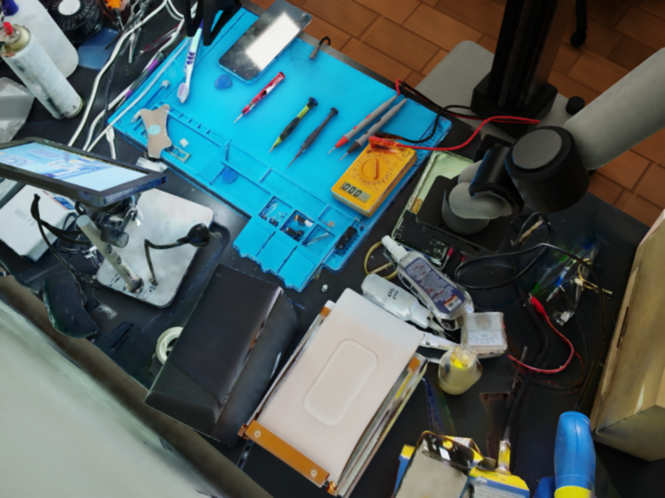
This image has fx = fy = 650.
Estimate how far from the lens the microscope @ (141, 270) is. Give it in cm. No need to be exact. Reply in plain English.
From the lens, the microscope @ (141, 270) is about 90 centimeters away.
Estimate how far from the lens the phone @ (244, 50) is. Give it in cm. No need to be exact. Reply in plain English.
From the lens, the phone @ (244, 50) is about 105 centimeters away.
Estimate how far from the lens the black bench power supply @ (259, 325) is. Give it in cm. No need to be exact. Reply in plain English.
From the lens, the black bench power supply @ (259, 325) is about 72 centimeters away.
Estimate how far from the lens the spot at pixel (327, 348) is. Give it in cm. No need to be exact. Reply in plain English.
From the lens, the spot at pixel (327, 348) is about 77 centimeters away.
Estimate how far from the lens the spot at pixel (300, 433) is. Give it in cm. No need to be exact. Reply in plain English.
From the lens, the spot at pixel (300, 433) is about 73 centimeters away.
